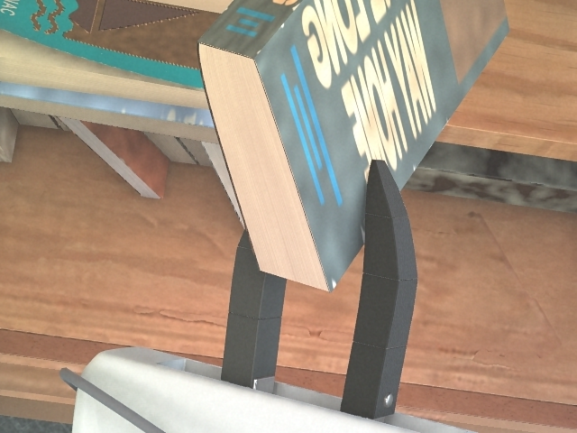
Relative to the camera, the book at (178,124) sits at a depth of 0.90m.
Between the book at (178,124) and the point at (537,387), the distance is 0.49m.
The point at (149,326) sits 1.25m from the camera.
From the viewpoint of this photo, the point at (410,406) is 1.25m away.
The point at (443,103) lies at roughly 0.67m from the camera.
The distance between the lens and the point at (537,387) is 1.27m.
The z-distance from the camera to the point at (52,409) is 1.28m.
